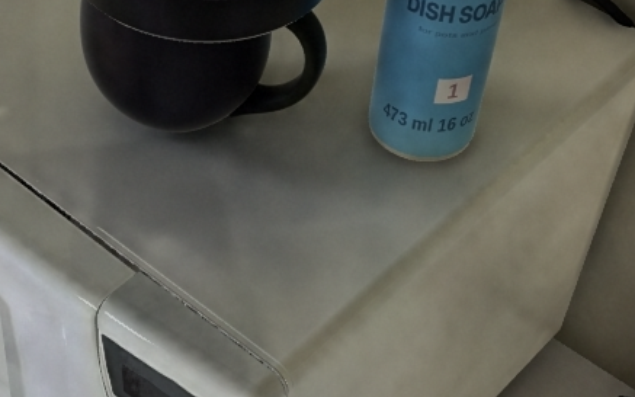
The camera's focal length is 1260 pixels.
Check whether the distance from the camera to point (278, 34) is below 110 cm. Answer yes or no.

yes

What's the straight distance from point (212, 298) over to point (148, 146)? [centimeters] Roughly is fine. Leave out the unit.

12

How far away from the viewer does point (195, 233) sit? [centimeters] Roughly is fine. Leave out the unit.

66

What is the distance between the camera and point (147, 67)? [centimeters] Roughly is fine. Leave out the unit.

65

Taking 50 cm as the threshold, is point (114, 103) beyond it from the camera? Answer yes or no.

yes

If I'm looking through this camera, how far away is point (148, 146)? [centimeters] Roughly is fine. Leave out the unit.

71

